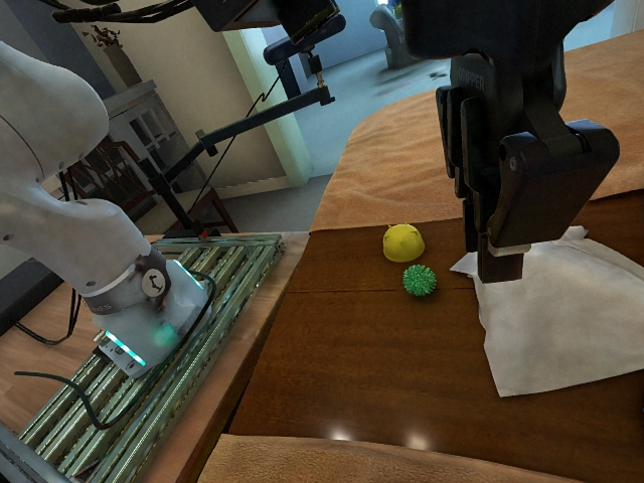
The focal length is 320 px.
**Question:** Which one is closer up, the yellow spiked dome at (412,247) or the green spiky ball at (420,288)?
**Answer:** the green spiky ball

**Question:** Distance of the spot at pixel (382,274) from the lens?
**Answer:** 46.9 cm

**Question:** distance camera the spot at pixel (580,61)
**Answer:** 78.1 cm

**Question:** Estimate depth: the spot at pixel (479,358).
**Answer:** 33.6 cm

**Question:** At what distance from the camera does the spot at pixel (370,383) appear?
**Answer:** 35.0 cm

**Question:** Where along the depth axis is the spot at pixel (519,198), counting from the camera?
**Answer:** 12.2 cm

